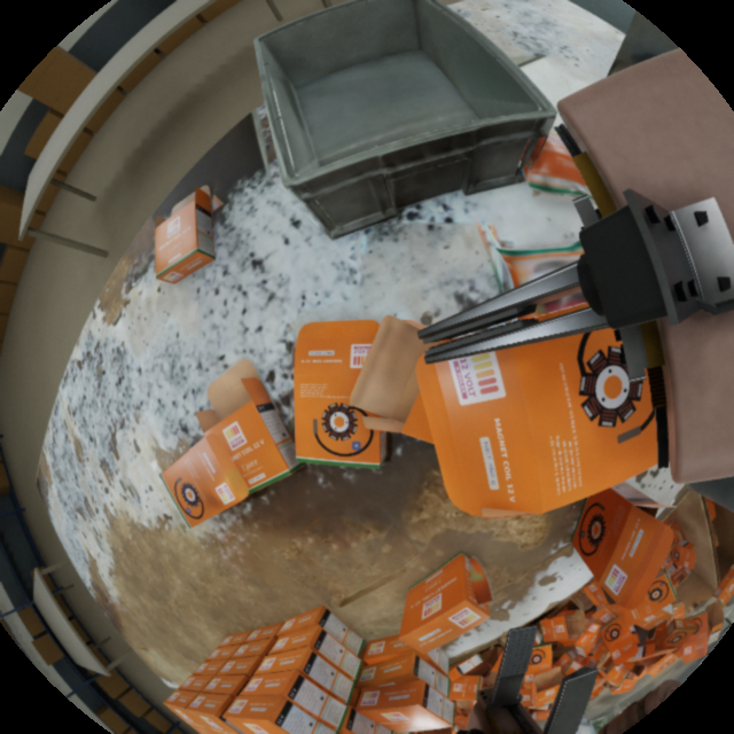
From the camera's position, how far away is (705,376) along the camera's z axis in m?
0.05

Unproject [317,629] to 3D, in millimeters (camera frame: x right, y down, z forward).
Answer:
(-75, 396, 343)

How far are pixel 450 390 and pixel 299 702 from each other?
42.1cm

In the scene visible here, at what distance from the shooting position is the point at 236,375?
1.405ft

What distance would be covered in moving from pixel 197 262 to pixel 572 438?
20.69 inches

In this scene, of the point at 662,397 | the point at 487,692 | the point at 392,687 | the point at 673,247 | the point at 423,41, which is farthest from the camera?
the point at 423,41

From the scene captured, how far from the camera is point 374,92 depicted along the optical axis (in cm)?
38.4

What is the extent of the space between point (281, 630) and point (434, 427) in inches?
19.76

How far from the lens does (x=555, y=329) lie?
94 millimetres

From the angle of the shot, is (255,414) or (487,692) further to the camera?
(255,414)

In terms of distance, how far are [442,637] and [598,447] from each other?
30.7 cm

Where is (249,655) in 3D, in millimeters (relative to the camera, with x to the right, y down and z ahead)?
(-201, 493, 334)

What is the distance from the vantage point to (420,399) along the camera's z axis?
29.3cm

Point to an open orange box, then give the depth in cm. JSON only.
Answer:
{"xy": [259, 467], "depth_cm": 37.1}

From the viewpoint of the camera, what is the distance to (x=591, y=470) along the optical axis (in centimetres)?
12.9

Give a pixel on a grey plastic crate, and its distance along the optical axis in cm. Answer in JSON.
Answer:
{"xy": [426, 120], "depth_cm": 36.6}

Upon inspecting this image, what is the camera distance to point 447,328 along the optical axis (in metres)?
0.13

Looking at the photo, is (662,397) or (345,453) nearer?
(662,397)

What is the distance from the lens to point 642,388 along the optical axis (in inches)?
4.76
